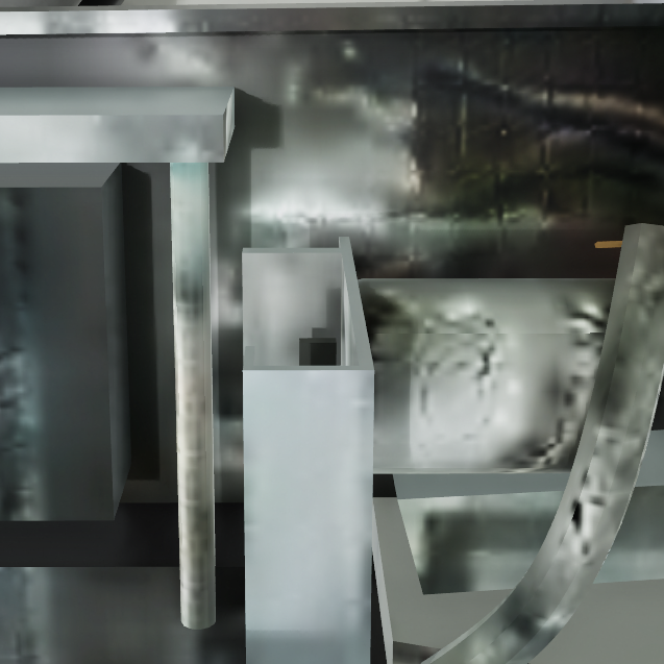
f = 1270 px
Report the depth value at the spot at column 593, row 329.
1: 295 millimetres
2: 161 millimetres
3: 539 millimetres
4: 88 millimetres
2

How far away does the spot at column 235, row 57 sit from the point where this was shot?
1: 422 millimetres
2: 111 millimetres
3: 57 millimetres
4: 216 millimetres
4

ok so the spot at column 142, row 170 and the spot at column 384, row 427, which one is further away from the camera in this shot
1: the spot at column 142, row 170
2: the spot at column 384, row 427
1

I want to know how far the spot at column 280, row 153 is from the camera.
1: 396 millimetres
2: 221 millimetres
2

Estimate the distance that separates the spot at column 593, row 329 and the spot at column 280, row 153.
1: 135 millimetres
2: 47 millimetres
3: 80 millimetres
3

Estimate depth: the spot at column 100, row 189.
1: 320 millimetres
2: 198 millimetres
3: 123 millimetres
2

